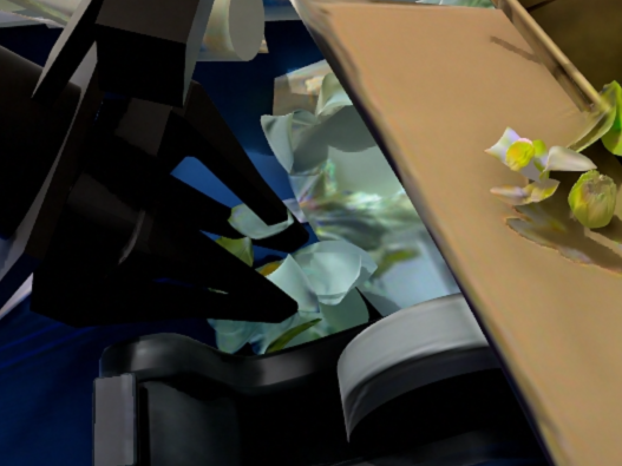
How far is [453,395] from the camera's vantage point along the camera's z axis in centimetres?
25.1

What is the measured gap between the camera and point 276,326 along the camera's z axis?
344 millimetres

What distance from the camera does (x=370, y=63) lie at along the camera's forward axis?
10.24 inches

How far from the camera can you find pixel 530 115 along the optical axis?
265 millimetres

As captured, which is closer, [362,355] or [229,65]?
[362,355]

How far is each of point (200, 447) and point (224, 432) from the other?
12mm

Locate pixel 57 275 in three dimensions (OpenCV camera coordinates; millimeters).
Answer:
(-85, 14, 302)

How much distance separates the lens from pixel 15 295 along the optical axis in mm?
371

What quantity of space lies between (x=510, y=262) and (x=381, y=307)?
0.453ft

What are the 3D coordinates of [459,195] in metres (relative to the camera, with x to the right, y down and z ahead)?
(0.039, -0.010, 0.231)

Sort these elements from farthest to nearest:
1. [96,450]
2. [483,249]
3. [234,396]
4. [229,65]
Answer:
[229,65] → [234,396] → [96,450] → [483,249]

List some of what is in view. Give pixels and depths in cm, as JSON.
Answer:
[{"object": "artificial flower sprig", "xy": [601, 203], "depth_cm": 23.0}]

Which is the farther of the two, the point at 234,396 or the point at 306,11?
the point at 234,396

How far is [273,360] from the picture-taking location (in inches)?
11.67

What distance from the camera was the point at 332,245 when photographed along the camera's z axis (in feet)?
1.127

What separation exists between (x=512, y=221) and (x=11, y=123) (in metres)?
0.151

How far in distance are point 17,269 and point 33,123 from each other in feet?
0.152

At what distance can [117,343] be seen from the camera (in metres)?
0.279
